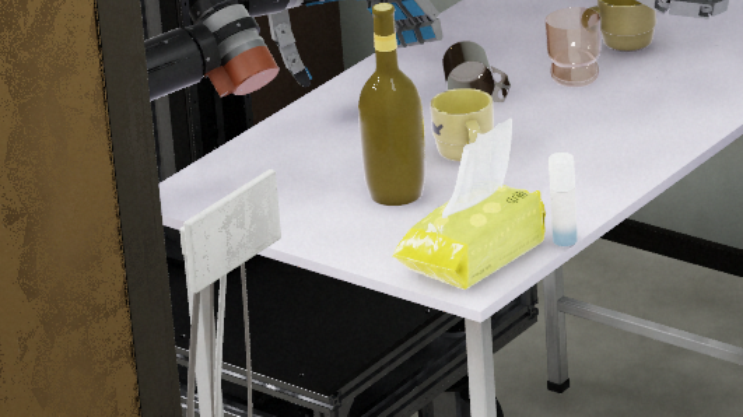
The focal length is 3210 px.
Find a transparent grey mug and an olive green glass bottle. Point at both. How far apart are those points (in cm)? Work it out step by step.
Transparent grey mug: pixel (465, 55), depth: about 450.1 cm
Olive green glass bottle: pixel (402, 112), depth: about 418.0 cm
Difference across the image: about 11.9 cm
Depth difference = 450.1 - 418.0 = 32.1 cm
Straight-line distance = sqrt(difference across the image^2 + depth difference^2) = sqrt(11.9^2 + 32.1^2) = 34.2 cm
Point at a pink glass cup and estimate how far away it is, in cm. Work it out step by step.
Position in the image: (565, 30)
Edges: (573, 7), (573, 86)
Size in the image = 86 - 7 = 79 px
True size: about 11.6 cm
Depth = focal length * true size / size in the image = 3210 * 11.6 / 79 = 471.3 cm
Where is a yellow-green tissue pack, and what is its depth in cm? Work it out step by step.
Position in the image: (469, 231)
Edges: (414, 271), (541, 193)
Size in the image = sqrt((541 - 414)^2 + (271 - 193)^2) = 149 px
True size: about 19.3 cm
Depth = focal length * true size / size in the image = 3210 * 19.3 / 149 = 415.8 cm
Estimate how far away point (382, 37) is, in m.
4.165
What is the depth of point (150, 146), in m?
3.386
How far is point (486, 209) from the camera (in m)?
4.043
